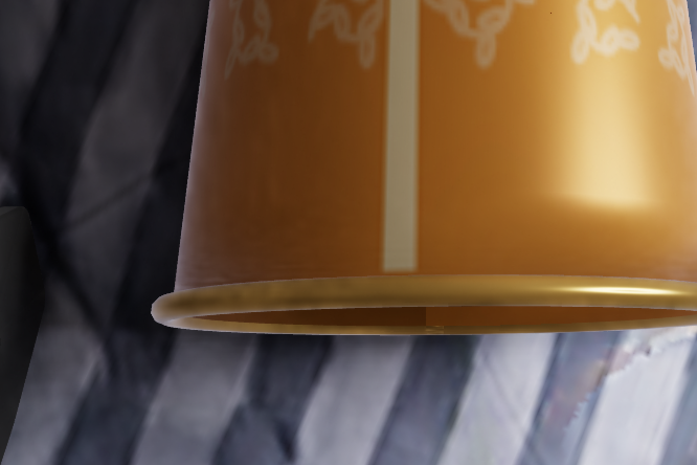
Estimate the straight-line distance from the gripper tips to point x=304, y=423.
approximately 4.7 centimeters
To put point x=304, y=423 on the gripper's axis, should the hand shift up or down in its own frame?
down
